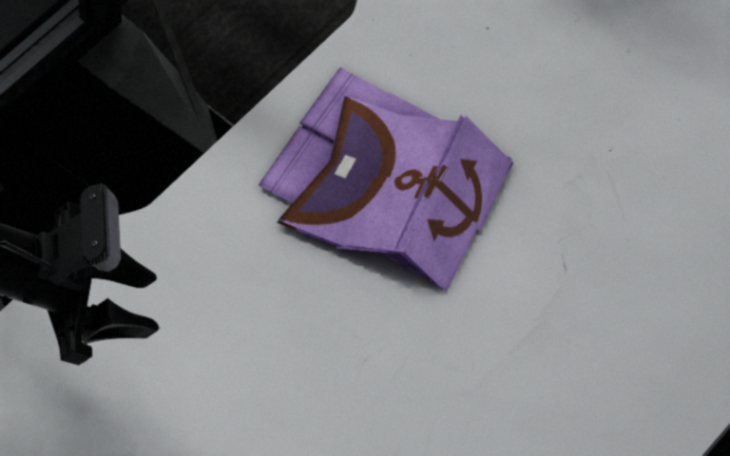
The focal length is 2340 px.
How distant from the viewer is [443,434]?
7.278 ft

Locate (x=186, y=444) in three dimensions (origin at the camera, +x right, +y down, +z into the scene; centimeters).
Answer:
(-16.7, 20.3, 219.6)

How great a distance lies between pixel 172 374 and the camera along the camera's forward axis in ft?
7.31

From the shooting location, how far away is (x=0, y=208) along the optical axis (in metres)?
2.82

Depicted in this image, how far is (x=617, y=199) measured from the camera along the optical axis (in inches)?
92.79

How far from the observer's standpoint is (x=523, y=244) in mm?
2324

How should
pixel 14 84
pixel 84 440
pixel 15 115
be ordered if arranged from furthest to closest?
pixel 15 115
pixel 14 84
pixel 84 440

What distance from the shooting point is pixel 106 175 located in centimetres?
288.8

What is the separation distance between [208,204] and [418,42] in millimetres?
292

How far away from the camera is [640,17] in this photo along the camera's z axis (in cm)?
246.7

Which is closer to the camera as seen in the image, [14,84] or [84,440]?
[84,440]

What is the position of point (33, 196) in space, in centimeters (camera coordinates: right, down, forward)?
(-40.1, -3.9, 283.8)

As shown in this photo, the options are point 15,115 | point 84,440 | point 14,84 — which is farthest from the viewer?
point 15,115

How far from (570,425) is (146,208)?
468 mm

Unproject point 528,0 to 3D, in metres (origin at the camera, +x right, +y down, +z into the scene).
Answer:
(0.172, -0.240, 2.468)

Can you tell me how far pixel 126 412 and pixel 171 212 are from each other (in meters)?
0.22

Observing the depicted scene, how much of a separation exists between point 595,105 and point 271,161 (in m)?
0.34

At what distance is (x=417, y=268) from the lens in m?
2.27

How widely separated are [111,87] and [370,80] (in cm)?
58.8

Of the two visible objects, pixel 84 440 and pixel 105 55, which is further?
pixel 105 55

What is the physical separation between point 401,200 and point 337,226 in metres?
0.07

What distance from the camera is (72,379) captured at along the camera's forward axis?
2220 millimetres
